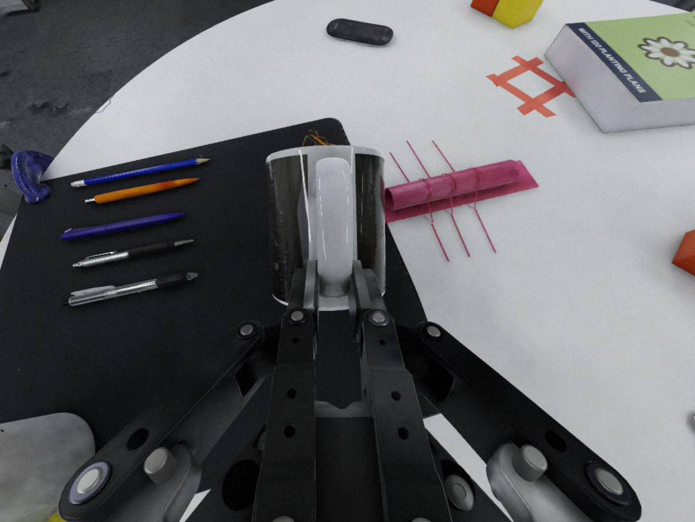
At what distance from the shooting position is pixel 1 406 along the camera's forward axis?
0.207m

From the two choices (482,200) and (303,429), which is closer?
(303,429)

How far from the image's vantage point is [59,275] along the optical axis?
0.813 feet

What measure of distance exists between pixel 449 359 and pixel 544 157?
375 mm

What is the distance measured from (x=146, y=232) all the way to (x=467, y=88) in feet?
1.607

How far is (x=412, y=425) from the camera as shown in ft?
0.223

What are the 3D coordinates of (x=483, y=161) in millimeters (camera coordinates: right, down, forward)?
(170, -132, 338)

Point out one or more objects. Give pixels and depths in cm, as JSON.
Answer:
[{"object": "blue clamp", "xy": [25, 163], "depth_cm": 26.9}, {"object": "blue pen", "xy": [138, 224], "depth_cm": 26.5}]

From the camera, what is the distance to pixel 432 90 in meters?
0.383

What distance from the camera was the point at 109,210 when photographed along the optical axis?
10.93 inches

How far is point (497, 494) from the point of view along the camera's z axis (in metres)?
0.077

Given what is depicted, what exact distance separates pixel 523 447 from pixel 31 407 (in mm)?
365

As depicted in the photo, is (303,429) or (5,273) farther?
(5,273)

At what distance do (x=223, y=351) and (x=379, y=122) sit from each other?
0.366 meters

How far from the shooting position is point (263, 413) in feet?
0.733

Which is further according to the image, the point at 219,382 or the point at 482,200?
the point at 482,200

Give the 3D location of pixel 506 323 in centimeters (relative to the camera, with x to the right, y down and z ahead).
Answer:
(14.8, 5.6, 26.8)

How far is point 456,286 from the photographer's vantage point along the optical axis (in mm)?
277
